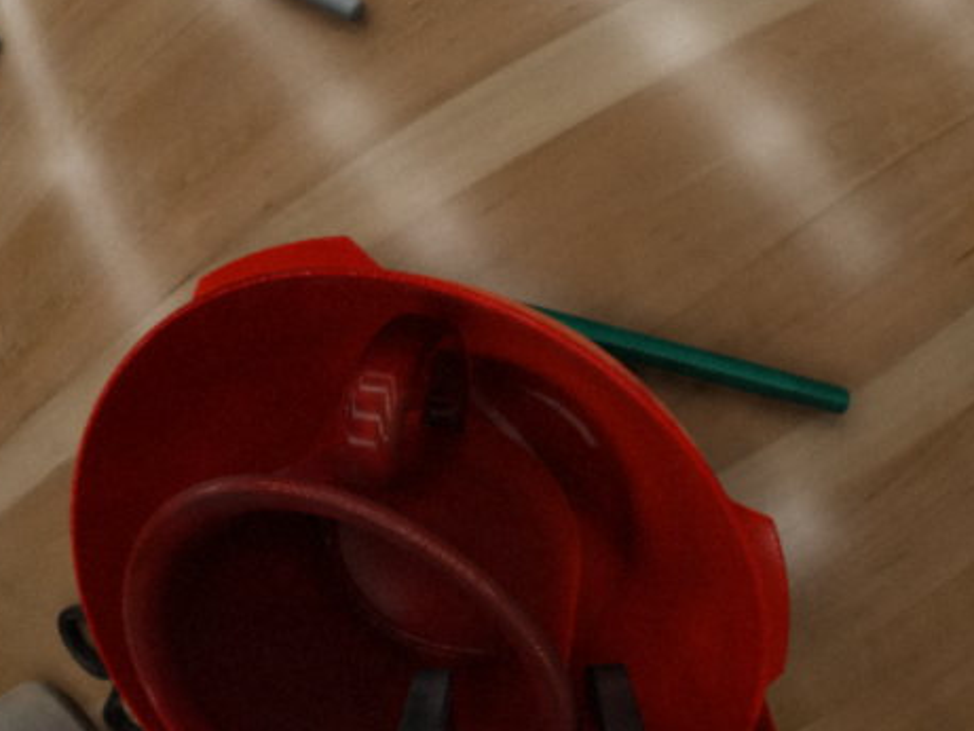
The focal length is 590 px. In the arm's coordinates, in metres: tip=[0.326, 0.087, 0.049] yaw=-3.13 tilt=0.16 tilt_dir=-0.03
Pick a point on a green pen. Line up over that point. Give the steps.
Green pen: pixel (717, 370)
Where the gripper would land: (553, 566)
Error right in the picture ≈ 0.042 m
Error up in the picture ≈ 0.055 m
Picture right, in the arm's axes = (cos(yaw), sin(yaw)) = (cos(-3.13), sin(-3.13)) = (-1.000, -0.012)
Picture up, in the arm's axes = (-sin(yaw), cos(yaw)) = (0.012, -1.000)
Move = error right × picture right + error up × picture up = 0.042 × (-1.000, -0.012) + 0.055 × (0.012, -1.000) = (-0.041, -0.056) m
New position = tip + move = (0.326, 0.087) + (-0.041, -0.056) = (0.285, 0.031) m
Length of the move = √((-0.041)² + (-0.056)²) = 0.069 m
Lined up before the move (within 0.02 m)? 0.069 ≥ 0.02, so no
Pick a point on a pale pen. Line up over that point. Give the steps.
Pale pen: pixel (334, 1)
Where the gripper would land: (553, 566)
Error right in the picture ≈ -0.067 m
Error up in the picture ≈ 0.167 m
Picture right, in the arm's axes = (cos(yaw), sin(yaw)) = (cos(-3.13), sin(-3.13)) = (-1.000, -0.012)
Picture up, in the arm's axes = (-sin(yaw), cos(yaw)) = (0.012, -1.000)
Move = error right × picture right + error up × picture up = -0.067 × (-1.000, -0.012) + 0.167 × (0.012, -1.000) = (0.069, -0.166) m
New position = tip + move = (0.326, 0.087) + (0.069, -0.166) = (0.395, -0.079) m
Length of the move = √(0.069² + (-0.166)²) = 0.180 m
Lined up before the move (within 0.02 m)? 0.180 ≥ 0.02, so no
